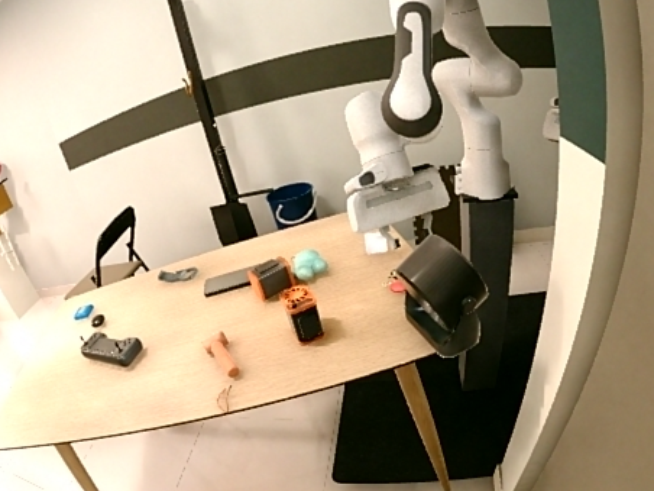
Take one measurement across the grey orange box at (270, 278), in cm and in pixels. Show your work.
Actual span: about 10.0 cm
Edges: (253, 287), (290, 269)
Span in pixels = sqrt((290 - 253)^2 + (287 - 269)^2) = 41 px
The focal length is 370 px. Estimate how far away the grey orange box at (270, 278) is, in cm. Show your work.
Distance = focal length * actual span / span in pixels = 370 * 10.0 / 41 = 90.2 cm
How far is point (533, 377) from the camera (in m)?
0.72
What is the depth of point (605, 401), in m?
0.43
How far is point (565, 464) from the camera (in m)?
0.56
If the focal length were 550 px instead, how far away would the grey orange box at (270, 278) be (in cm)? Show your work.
Distance = focal length * actual span / span in pixels = 550 * 10.0 / 41 = 134.1 cm
